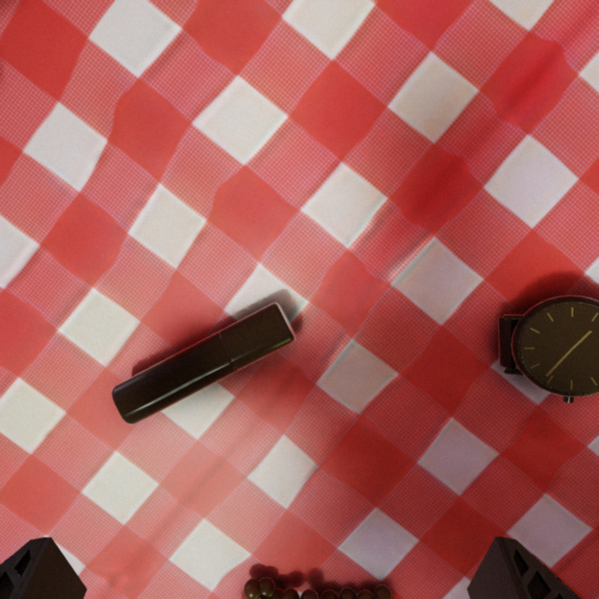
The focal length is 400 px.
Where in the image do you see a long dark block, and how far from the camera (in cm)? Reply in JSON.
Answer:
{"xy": [240, 337], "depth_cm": 15.3}

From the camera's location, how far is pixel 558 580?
0.269ft

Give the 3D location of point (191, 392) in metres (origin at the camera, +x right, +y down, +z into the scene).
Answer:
(-0.042, 0.036, 0.156)

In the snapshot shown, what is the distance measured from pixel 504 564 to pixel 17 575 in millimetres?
101

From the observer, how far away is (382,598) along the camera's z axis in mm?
173

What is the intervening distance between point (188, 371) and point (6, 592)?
0.265 feet

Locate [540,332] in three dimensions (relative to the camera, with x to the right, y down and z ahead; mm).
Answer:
(88, 12, 147)

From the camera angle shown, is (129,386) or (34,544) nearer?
(34,544)

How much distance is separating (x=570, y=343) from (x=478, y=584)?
0.292 ft

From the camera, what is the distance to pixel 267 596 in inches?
6.74

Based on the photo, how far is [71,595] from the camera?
0.097 metres

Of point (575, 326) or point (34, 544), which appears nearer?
point (34, 544)

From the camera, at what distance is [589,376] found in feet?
0.471

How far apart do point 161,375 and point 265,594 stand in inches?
4.13

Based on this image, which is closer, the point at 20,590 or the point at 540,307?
the point at 20,590

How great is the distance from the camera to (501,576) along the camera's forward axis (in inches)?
3.41

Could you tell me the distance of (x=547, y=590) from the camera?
0.082m

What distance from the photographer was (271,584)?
173 mm
